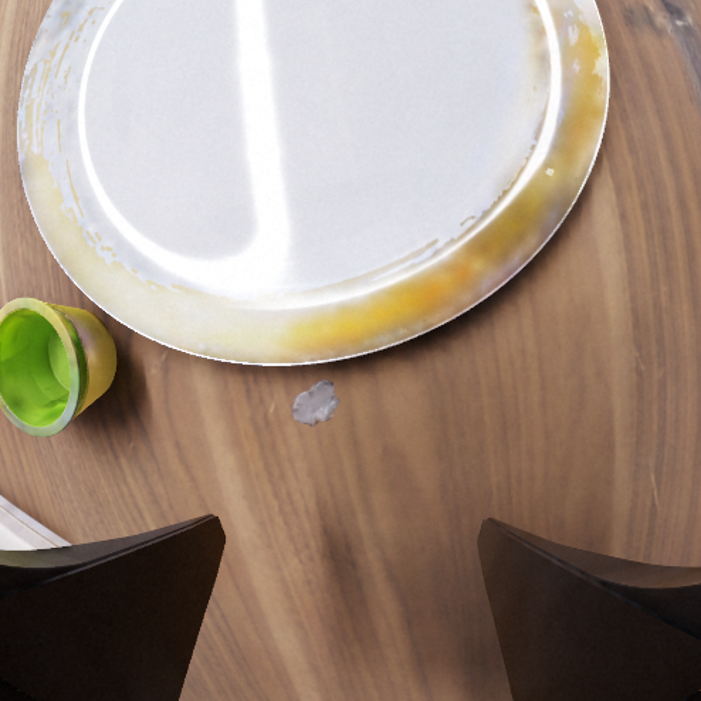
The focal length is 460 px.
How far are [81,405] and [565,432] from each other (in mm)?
200

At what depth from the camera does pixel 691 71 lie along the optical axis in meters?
0.145

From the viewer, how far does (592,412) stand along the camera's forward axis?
0.174 m

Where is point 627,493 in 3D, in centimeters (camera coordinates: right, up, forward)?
(12.8, -6.8, 17.8)

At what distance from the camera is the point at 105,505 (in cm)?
20.0

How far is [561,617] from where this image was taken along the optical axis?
0.206 ft

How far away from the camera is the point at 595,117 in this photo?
0.141 metres

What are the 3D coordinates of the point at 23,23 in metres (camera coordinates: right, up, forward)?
(-0.191, 0.183, 0.165)

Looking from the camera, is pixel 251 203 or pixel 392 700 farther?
pixel 392 700

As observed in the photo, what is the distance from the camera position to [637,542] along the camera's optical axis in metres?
0.182

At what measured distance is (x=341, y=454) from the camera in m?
0.185

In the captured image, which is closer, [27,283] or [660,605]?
[660,605]

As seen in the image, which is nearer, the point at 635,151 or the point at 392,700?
the point at 635,151

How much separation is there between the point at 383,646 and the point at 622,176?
0.249 meters

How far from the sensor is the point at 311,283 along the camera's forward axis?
0.560 ft

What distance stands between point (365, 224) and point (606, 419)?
13.1 centimetres

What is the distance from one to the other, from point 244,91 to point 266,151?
0.029m
